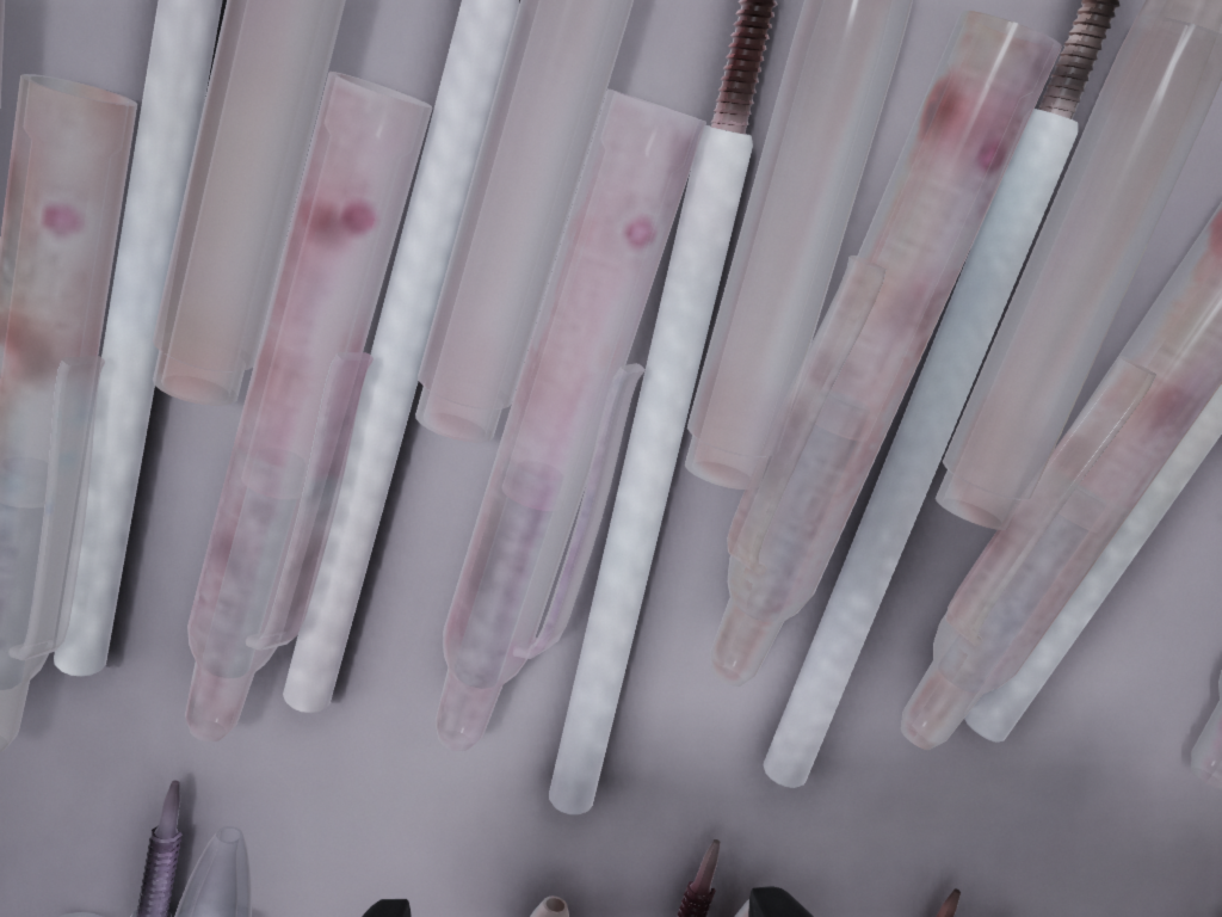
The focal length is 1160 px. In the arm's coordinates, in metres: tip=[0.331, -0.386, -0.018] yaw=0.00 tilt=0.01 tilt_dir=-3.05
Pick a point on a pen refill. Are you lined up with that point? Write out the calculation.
Pen refill: at (606, 674)
Going straight down, the gripper lands at: (575, 712)
Error right in the image: about 0.004 m
Error up in the image: about 0.006 m
Image right, in the arm's axes = (cos(yaw), sin(yaw)) = (cos(0.00), sin(0.00)) = (1.000, 0.000)
Image up, in the arm's axes = (-sin(yaw), cos(yaw)) = (0.000, 1.000)
Move = error right * image right + error up * image up = 0.004 * (1.000, 0.000) + 0.006 * (0.000, 1.000) = (0.004, 0.006) m
Goal = tip + move = (0.331, -0.386) + (0.004, 0.006) = (0.335, -0.380) m
Distance to move = sqrt(0.004^2 + 0.006^2) = 0.007 m
Lined up (within 0.02 m)? 0.007 < 0.02, so yes
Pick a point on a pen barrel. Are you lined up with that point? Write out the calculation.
Pen barrel: at (499, 332)
Going straight down, the gripper lands at: (575, 712)
Error right in the image: about -0.007 m
Error up in the image: about 0.050 m
Image right, in the arm's axes = (cos(yaw), sin(yaw)) = (cos(0.00), sin(0.00)) = (1.000, 0.000)
Image up, in the arm's axes = (-sin(yaw), cos(yaw)) = (0.000, 1.000)
Move = error right * image right + error up * image up = -0.007 * (1.000, 0.000) + 0.050 * (0.000, 1.000) = (-0.007, 0.050) m
Goal = tip + move = (0.331, -0.386) + (-0.007, 0.050) = (0.324, -0.336) m
Distance to move = sqrt((-0.007)^2 + 0.050^2) = 0.050 m
Lined up (within 0.02 m)? 0.050 >= 0.02, so no
